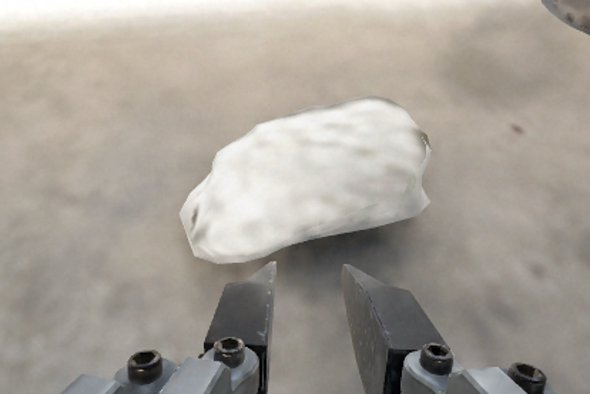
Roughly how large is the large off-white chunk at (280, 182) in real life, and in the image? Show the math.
Real span: about 15.7 cm
Opposite edges: (181, 209), (428, 144)
Apparent span = sqrt((428 - 181)^2 + (209 - 144)^2) = 255 px
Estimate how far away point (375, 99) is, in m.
0.252
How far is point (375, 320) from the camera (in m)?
0.081
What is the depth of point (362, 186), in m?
0.203
